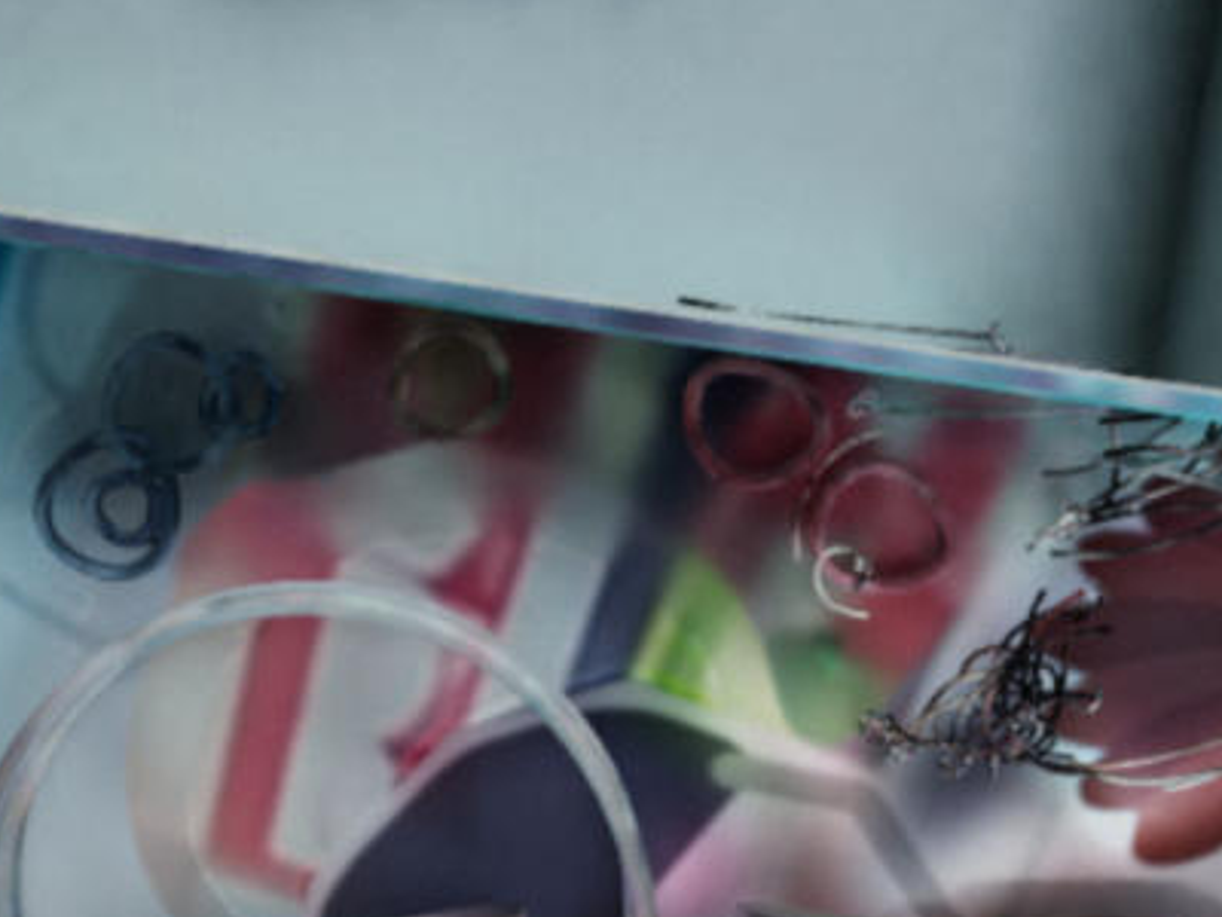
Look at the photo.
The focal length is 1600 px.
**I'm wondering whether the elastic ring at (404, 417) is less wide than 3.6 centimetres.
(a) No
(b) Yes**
(b)

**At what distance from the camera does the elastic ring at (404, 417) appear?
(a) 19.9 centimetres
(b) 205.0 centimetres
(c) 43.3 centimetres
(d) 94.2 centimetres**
(a)

